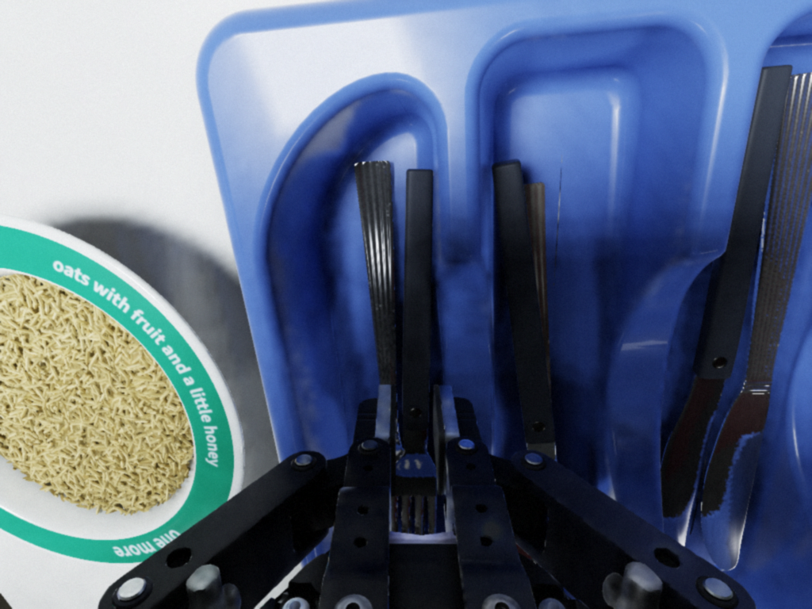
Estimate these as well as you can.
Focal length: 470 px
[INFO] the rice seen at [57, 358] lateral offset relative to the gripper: left 15 centimeters
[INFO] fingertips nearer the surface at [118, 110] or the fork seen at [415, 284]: the fork seen at [415, 284]
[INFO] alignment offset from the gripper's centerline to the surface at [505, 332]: right 4 centimeters and up 2 centimeters
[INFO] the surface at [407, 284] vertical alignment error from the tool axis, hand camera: up 5 centimeters
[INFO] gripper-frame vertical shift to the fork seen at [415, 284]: up 5 centimeters
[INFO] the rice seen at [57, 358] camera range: 19 centimeters
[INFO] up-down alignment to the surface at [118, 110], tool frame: up 11 centimeters
